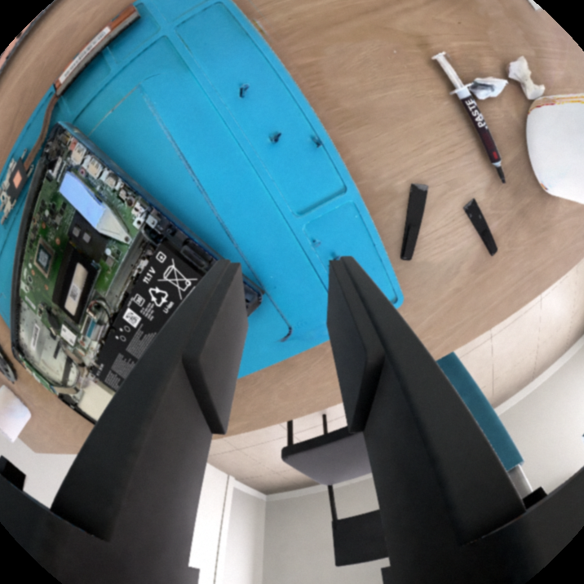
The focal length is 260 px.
Along the camera's viewing axis, the surface at x=161, y=88 is 12.7 centimetres out.
The distance from the camera to the black tapered bar at x=409, y=242 is 17.9 centimetres.
The chair at x=327, y=460 is at a depth of 82.7 centimetres.
The z-distance from the camera to the laptop heatsink at x=37, y=147 is 12.7 centimetres.
Between the white paper roll at x=27, y=410 and the thermal paste syringe at x=477, y=119, the one lying at greater depth is the white paper roll.
The distance between the lens and the surface at x=291, y=64 is 12.6 centimetres.
Of the surface at x=248, y=441 and the surface at x=95, y=255, the lower depth value goes to the surface at x=95, y=255.
The depth of the surface at x=287, y=119 is 14.3 centimetres.
